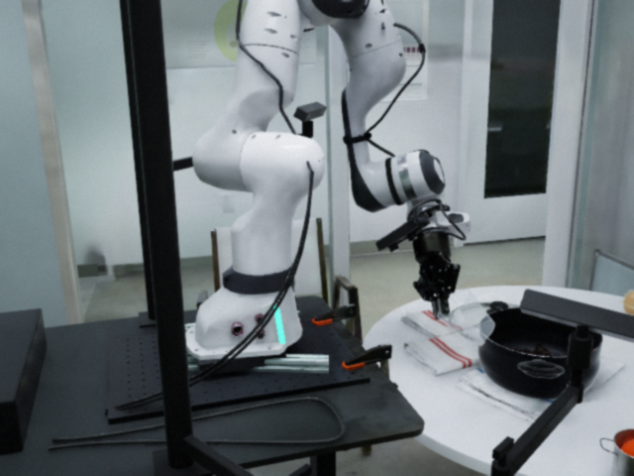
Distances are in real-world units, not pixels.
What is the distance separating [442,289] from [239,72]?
1.844 ft

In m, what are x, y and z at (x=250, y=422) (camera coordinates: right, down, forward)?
(-0.108, 0.297, 1.039)

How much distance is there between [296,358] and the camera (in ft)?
3.840

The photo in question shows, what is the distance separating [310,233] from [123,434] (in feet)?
5.104

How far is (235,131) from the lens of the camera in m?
1.127

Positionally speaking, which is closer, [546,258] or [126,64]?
[126,64]

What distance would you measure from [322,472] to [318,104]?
1035mm

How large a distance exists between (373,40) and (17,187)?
160.8 cm

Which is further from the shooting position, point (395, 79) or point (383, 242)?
point (383, 242)

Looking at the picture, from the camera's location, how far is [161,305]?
33.30 inches

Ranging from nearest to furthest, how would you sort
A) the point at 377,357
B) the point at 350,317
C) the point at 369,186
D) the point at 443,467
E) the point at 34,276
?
the point at 377,357
the point at 369,186
the point at 350,317
the point at 443,467
the point at 34,276

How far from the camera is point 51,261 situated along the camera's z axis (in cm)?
237.2

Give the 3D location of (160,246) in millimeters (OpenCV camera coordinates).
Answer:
(-198, 11, 821)

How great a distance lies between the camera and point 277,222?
3.708ft

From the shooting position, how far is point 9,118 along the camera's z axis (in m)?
2.214

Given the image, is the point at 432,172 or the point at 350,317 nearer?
the point at 432,172

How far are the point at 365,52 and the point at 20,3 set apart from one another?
58.25 inches

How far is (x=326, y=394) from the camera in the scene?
44.14 inches

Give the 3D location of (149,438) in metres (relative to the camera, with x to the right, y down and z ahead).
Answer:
(-0.260, 0.311, 1.000)

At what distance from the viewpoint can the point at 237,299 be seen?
3.816ft

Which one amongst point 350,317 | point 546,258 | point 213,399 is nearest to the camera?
point 213,399

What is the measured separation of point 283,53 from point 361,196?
337mm

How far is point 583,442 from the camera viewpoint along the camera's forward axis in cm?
114.4
